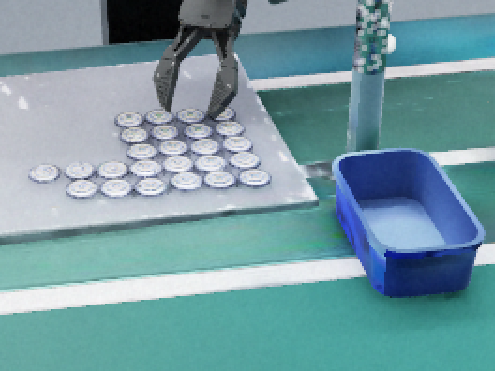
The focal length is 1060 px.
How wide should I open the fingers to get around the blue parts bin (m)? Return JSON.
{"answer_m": 0.15}
